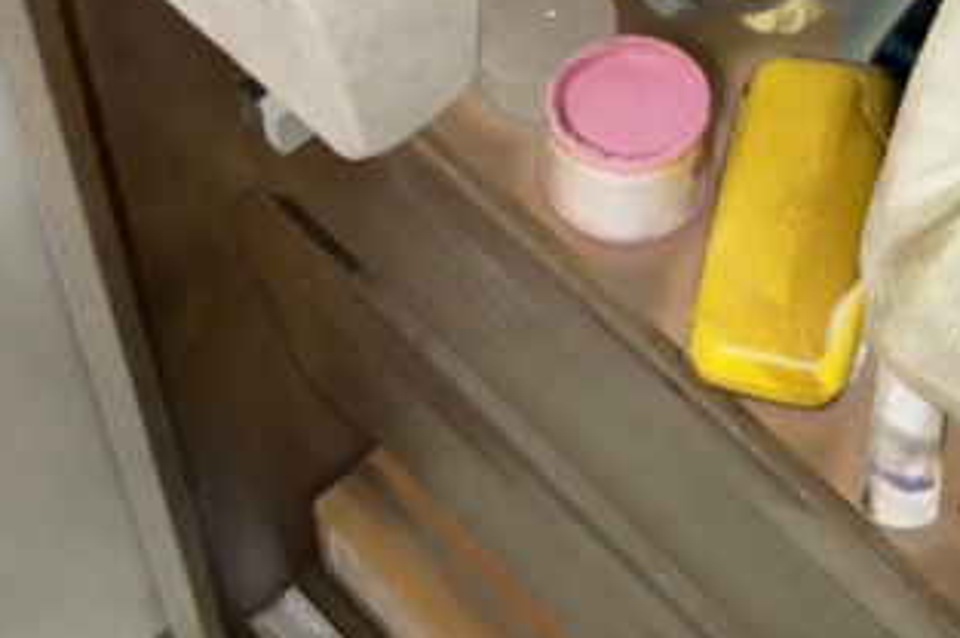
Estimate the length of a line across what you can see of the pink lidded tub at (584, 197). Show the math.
True size ≈ 6.6 cm
Opposite edges: (546, 187), (702, 193)
Apparent size = √((702 − 546)² + (193 − 187)²) = 156 px
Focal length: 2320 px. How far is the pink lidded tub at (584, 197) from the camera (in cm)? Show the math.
Depth = focal length × true size ÷ apparent size = 2320 × 6.6 ÷ 156 = 98.2 cm
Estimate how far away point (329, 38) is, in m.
0.476
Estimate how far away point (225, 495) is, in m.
1.496
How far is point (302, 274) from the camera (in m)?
1.258
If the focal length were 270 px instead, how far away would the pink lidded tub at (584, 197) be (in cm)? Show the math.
Depth = focal length × true size ÷ apparent size = 270 × 6.6 ÷ 156 = 11.4 cm
